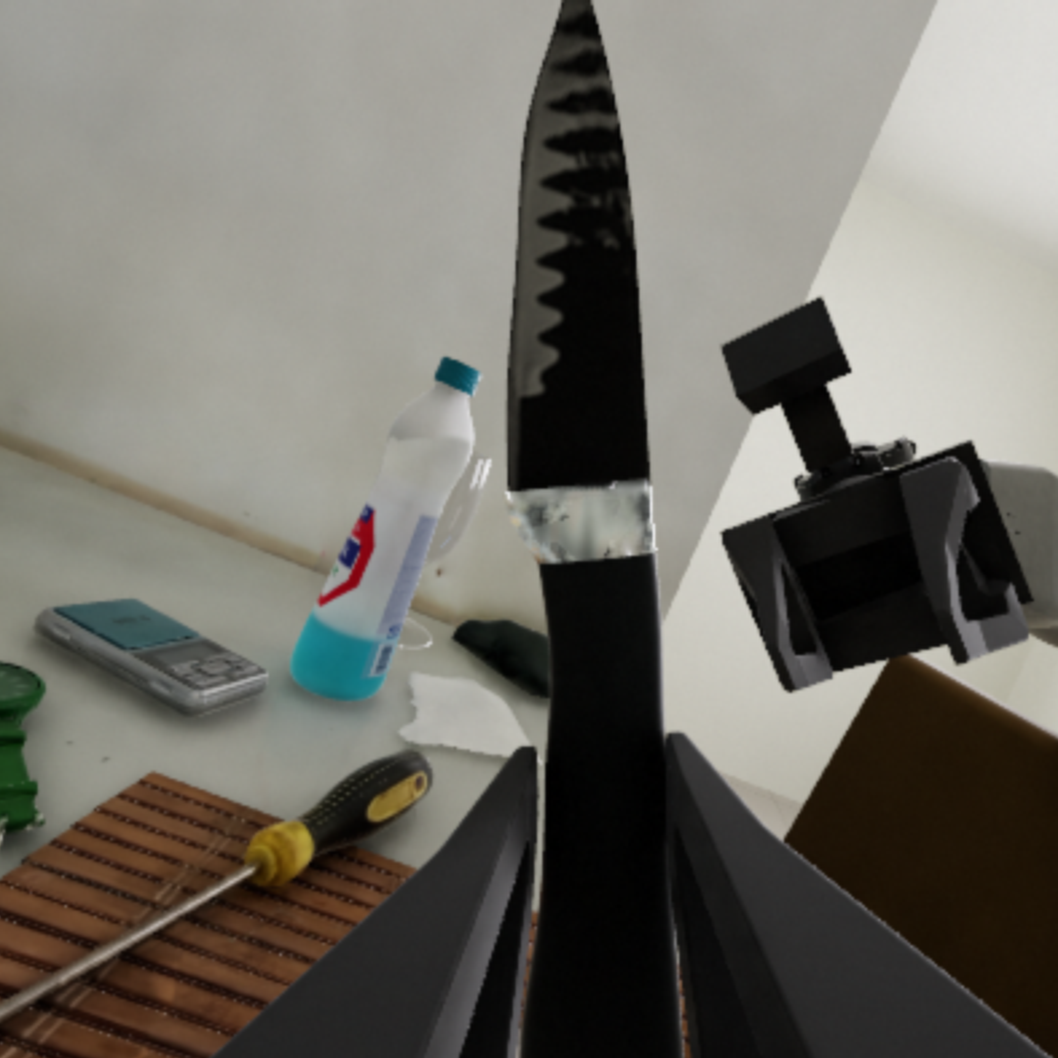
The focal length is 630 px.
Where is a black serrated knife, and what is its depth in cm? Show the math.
Position in the image: (567, 267)
Edge pixels: (524, 539), (654, 536)
Size in the image = sqrt((654 - 524)**2 + (539 - 536)**2) = 130 px
Real size ~ 2.2 cm
Distance from the camera = focal length * real size / size in the image = 630 * 2.2 / 130 = 10.7 cm
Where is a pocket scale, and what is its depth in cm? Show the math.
Position in the image: (124, 645)
Edge pixels: (64, 605), (241, 701)
Size in the image = sqrt((241 - 64)**2 + (701 - 605)**2) = 201 px
Real size ~ 12.2 cm
Distance from the camera = focal length * real size / size in the image = 630 * 12.2 / 201 = 38.2 cm
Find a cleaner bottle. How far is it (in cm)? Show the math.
Position in the image: (369, 618)
Edge pixels: (324, 698), (459, 391)
Size in the image = sqrt((459 - 324)**2 + (698 - 391)**2) = 335 px
Real size ~ 23.9 cm
Distance from the camera = focal length * real size / size in the image = 630 * 23.9 / 335 = 44.9 cm
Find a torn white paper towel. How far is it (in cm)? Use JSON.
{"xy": [449, 702], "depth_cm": 51.3}
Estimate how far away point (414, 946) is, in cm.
5.7
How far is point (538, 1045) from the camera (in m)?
0.106
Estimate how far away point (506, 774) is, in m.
0.094
